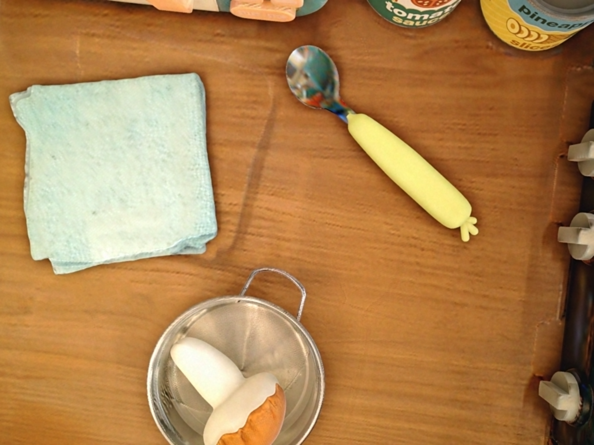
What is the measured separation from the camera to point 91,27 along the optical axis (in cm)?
35.8

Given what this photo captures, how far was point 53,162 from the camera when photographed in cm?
35.2

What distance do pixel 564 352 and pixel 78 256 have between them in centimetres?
29.7

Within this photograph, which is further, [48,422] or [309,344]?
[48,422]

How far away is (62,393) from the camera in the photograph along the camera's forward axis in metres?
0.36

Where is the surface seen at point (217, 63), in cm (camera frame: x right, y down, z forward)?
(-4.8, -9.7, 35.8)

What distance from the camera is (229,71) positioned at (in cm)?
35.8

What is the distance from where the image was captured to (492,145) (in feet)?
1.18

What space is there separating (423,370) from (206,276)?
144 millimetres

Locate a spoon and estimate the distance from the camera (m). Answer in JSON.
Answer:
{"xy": [305, 72], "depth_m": 0.349}

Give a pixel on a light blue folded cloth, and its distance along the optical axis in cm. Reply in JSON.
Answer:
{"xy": [143, 155], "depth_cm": 35.2}

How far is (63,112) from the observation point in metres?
0.35

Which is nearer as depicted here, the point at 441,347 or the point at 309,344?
the point at 309,344

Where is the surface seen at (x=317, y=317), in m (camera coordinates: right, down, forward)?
(0.012, 0.058, 0.360)

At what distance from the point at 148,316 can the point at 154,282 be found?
2.1 cm

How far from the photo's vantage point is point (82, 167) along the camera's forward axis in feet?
1.15

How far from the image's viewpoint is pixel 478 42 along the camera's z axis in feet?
1.17

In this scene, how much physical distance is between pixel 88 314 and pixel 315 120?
0.18m
